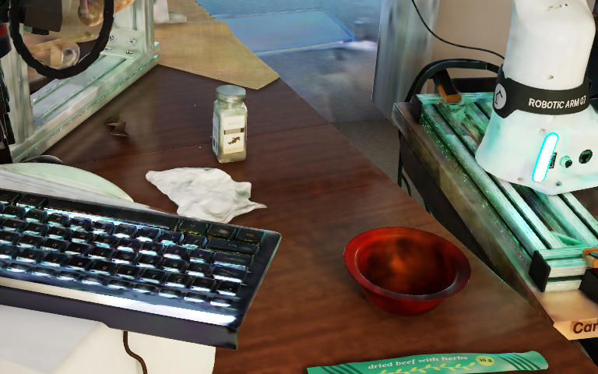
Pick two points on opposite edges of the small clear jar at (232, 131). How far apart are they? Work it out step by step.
True size: about 5.2 cm
Endpoints: (212, 131), (246, 131)
Apparent size = 246 - 212 = 34 px
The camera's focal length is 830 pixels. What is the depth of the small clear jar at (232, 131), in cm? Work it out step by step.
Distance from the camera = focal length * true size / apparent size = 830 * 5.2 / 34 = 126.9 cm
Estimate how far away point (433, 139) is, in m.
1.356
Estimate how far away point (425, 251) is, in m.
1.006
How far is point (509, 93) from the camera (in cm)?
113.8
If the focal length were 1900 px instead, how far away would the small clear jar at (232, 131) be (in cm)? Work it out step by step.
Distance from the camera = focal length * true size / apparent size = 1900 * 5.2 / 34 = 290.6 cm
